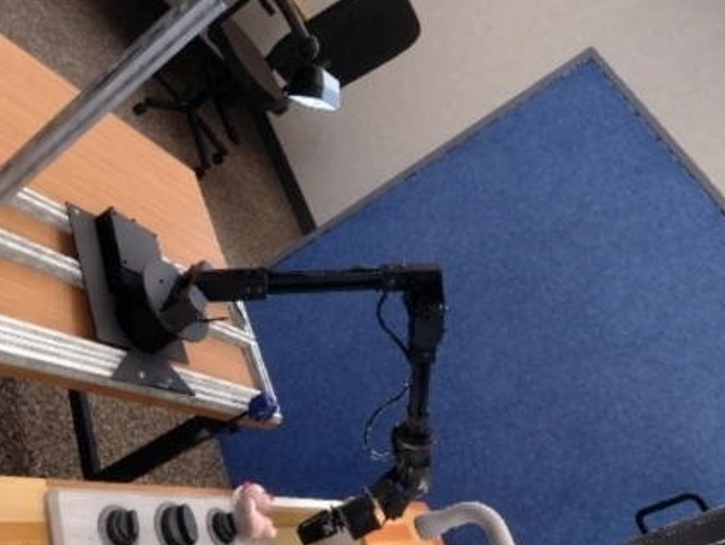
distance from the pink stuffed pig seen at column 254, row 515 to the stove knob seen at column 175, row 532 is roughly 0.14 m
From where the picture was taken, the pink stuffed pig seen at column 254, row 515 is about 0.69 m away.
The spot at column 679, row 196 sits 1.42 m from the camera.
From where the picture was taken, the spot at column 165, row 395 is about 0.71 m away.
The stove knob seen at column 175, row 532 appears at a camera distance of 0.57 m.
